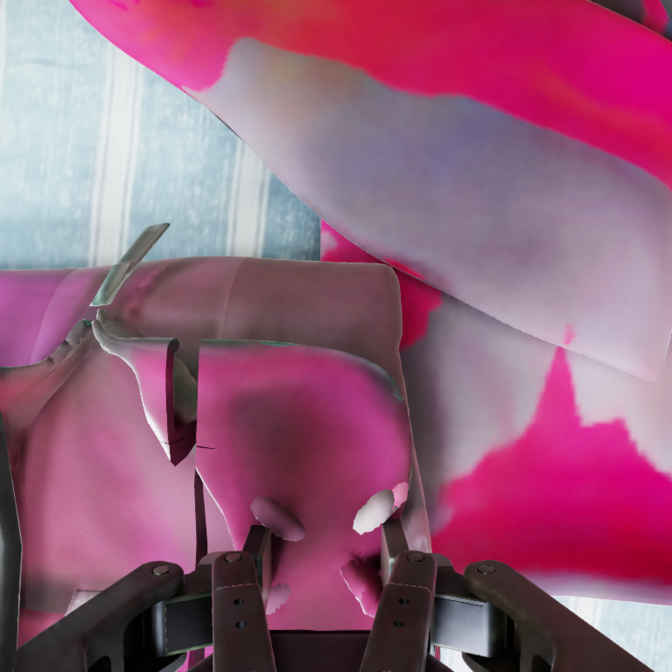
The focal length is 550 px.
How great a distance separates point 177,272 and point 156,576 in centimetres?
13.3

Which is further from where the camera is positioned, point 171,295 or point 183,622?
point 171,295

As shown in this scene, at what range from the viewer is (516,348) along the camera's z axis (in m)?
0.274

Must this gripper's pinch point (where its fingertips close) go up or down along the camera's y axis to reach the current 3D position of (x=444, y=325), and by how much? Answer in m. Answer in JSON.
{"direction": "up", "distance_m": 0.078}

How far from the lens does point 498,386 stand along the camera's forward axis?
276mm

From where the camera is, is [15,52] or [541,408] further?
[15,52]

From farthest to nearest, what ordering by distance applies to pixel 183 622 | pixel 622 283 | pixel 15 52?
pixel 15 52 > pixel 622 283 > pixel 183 622

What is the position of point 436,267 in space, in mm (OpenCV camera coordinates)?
(49, -34, 269)

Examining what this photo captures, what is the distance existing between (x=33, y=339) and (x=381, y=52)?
0.207 meters

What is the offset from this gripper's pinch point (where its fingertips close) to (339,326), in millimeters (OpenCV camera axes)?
(5, -77, 25)

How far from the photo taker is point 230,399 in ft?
0.602

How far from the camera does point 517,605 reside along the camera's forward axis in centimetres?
13.4

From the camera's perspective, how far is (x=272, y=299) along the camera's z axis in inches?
9.03

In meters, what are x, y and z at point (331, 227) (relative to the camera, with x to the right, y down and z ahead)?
(-0.003, -0.057, 0.288)

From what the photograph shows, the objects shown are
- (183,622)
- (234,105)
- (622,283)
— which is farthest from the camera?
(234,105)

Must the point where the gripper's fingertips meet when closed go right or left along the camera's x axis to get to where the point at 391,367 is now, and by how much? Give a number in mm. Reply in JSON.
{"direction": "right", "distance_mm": 26}

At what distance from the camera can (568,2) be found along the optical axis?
0.244 m

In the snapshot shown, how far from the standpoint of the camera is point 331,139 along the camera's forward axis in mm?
266

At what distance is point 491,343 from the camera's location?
0.275 meters

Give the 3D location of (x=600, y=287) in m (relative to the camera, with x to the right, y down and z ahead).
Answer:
(0.120, -0.022, 0.250)

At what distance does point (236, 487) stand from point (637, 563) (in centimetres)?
23.1

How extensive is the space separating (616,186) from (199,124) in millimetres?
215

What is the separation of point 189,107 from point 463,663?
36.1 cm

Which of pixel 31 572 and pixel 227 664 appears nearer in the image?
pixel 227 664

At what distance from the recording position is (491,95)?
0.253 metres

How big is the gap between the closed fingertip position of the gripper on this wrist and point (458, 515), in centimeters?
11.3

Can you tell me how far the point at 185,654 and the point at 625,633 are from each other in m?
0.296
